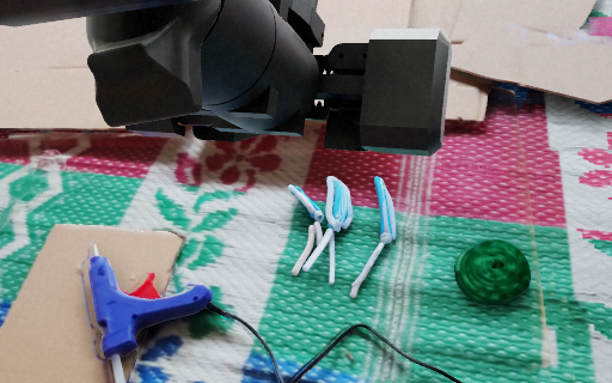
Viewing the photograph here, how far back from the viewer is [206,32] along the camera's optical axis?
177 mm

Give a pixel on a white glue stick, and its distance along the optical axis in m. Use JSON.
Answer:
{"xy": [117, 366], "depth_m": 0.482}

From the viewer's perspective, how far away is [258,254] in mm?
558

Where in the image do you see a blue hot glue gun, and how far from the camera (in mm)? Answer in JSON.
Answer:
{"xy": [118, 321], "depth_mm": 500}

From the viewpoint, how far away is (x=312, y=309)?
509mm

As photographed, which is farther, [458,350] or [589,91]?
[589,91]

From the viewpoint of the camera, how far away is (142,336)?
511 millimetres

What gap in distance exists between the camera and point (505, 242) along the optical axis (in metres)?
0.507

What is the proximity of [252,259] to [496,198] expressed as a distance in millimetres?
261

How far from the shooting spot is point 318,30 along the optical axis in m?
0.272

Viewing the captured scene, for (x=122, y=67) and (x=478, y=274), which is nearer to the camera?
(x=122, y=67)

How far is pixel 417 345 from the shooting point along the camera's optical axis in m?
0.471

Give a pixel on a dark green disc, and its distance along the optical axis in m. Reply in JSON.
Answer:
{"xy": [475, 269], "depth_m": 0.493}

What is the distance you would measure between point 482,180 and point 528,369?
205mm

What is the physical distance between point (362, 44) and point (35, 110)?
610 mm

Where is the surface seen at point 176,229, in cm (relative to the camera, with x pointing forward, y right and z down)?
(59.7, -14.4, 4.2)

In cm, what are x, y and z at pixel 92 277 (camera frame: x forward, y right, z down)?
(53.6, -21.3, 8.5)

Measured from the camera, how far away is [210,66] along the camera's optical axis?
0.193 m

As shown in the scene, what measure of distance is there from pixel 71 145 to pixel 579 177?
620mm
